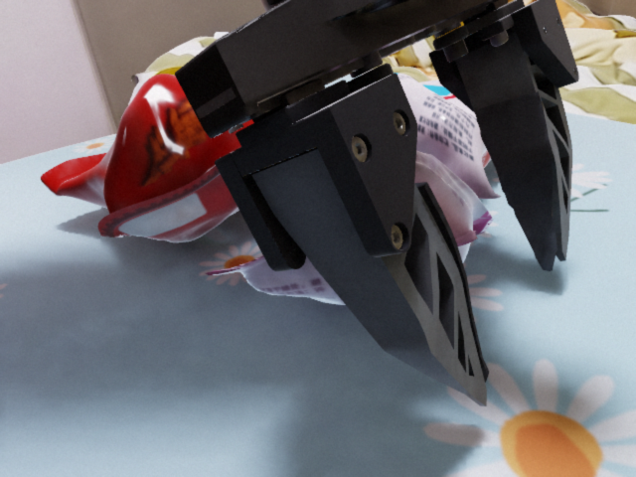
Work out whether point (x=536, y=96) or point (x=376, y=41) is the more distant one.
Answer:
Point (x=536, y=96)
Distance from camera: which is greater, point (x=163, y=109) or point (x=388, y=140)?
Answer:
Point (x=163, y=109)
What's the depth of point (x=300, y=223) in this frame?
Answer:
About 11.6 centimetres
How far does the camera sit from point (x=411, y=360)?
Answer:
About 12.6 centimetres
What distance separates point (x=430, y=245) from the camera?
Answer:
About 12.0 centimetres
